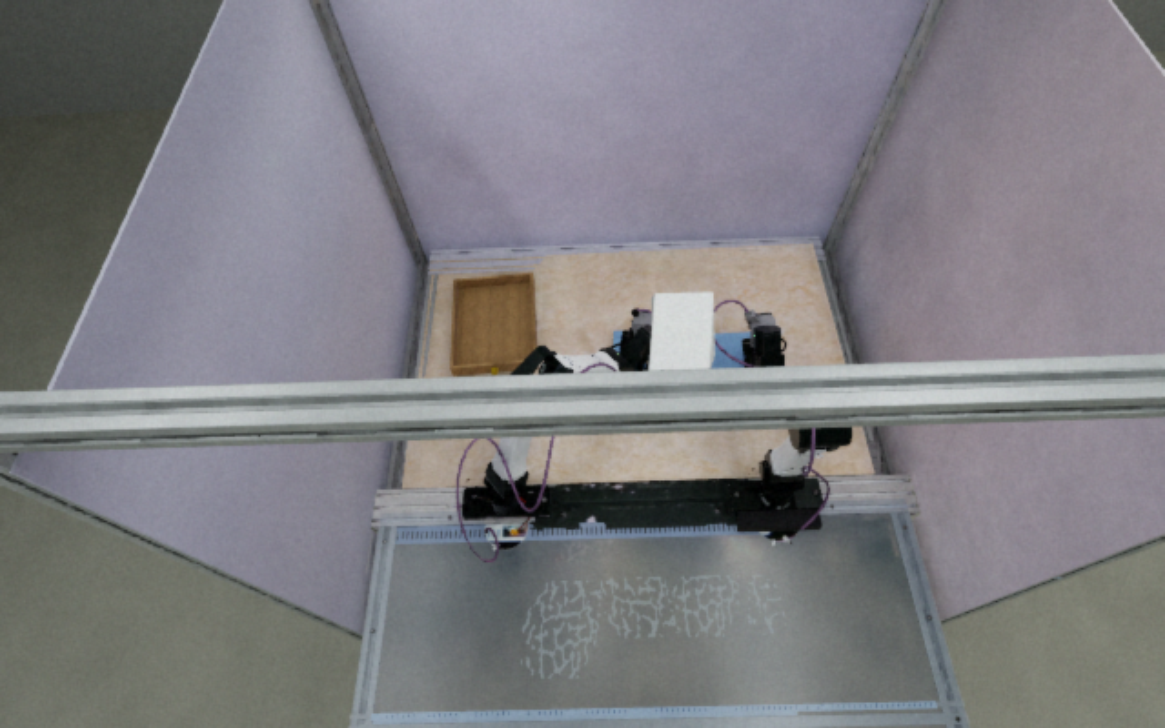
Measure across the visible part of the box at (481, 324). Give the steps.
Physical size: about 23.3 cm
Edges: (451, 326), (536, 322)
Apparent size = sqrt((536 - 451)^2 + (326 - 322)^2) = 85 px
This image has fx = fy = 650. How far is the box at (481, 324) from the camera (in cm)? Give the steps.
Distance from the camera = focal length * physical size / apparent size = 650 * 23.3 / 85 = 178.2 cm
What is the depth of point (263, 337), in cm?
104.0
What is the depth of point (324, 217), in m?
1.298
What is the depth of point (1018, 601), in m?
2.057
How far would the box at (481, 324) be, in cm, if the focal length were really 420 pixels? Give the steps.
Distance from the camera = focal length * physical size / apparent size = 420 * 23.3 / 85 = 115.1 cm
